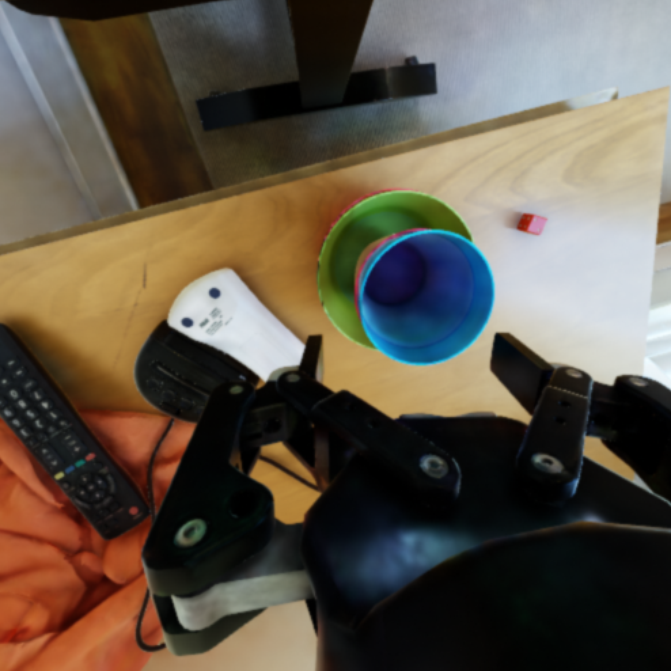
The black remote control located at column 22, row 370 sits 10.9in from the camera.
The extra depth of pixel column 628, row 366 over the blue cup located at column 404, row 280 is 3.8in.
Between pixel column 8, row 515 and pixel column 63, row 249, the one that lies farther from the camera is pixel column 8, row 515.
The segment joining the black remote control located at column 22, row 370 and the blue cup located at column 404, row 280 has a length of 12.7in.
